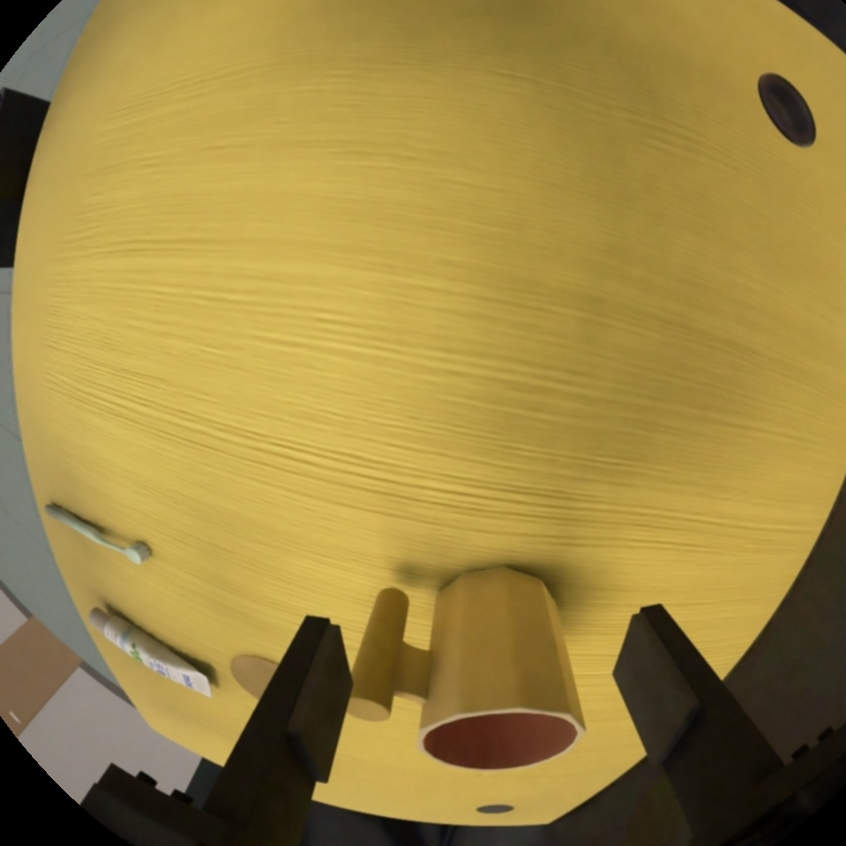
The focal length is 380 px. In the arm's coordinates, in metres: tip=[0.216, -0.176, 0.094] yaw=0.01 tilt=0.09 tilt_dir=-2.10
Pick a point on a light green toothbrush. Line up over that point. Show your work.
Light green toothbrush: at (56, 513)
Going straight down, the gripper lands at: (480, 479)
Offset right in the image: about -0.420 m
Offset up in the image: about -0.081 m
Image right, in the arm's axes = (cos(yaw), sin(yaw)) = (cos(0.01), sin(0.01)) = (1.000, 0.010)
Image up, in the arm's axes = (-sin(yaw), cos(yaw)) = (-0.010, 1.000)
Move = offset right * image right + offset up * image up = -0.420 * (1.000, 0.010) + (-0.081) * (-0.010, 1.000) = (-0.419, -0.085) m
Target = tip + move = (0.216, -0.176) + (-0.419, -0.085) = (-0.203, -0.261) m
Length of the move = sqrt((-0.419)^2 + (-0.085)^2) = 0.428 m
Lined up before moving (within 0.02 m)? 0.428 >= 0.02, so no
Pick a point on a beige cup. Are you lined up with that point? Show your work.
Beige cup: at (527, 687)
Going straight down, the gripper lands at: (480, 479)
Offset right in the image: about 0.020 m
Offset up in the image: about -0.059 m
Image right, in the arm's axes = (cos(yaw), sin(yaw)) = (cos(0.01), sin(0.01)) = (1.000, 0.010)
Image up, in the arm's axes = (-sin(yaw), cos(yaw)) = (-0.010, 1.000)
Move = offset right * image right + offset up * image up = 0.020 * (1.000, 0.010) + (-0.059) * (-0.010, 1.000) = (0.021, -0.059) m
Target = tip + move = (0.216, -0.176) + (0.021, -0.059) = (0.237, -0.235) m
Length of the move = sqrt(0.021^2 + (-0.059)^2) = 0.063 m
Lined up (within 0.02 m)? 0.063 >= 0.02, so no
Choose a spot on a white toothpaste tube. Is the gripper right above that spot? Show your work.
White toothpaste tube: at (112, 631)
Going straight down, the gripper lands at: (480, 479)
Offset right in the image: about -0.383 m
Offset up in the image: about -0.215 m
Image right, in the arm's axes = (cos(yaw), sin(yaw)) = (cos(0.01), sin(0.01)) = (1.000, 0.010)
Image up, in the arm's axes = (-sin(yaw), cos(yaw)) = (-0.010, 1.000)
Move = offset right * image right + offset up * image up = -0.383 * (1.000, 0.010) + (-0.215) * (-0.010, 1.000) = (-0.381, -0.219) m
Target = tip + move = (0.216, -0.176) + (-0.381, -0.219) = (-0.165, -0.395) m
Length of the move = sqrt((-0.381)^2 + (-0.219)^2) = 0.439 m
Lined up (within 0.02 m)? 0.439 >= 0.02, so no
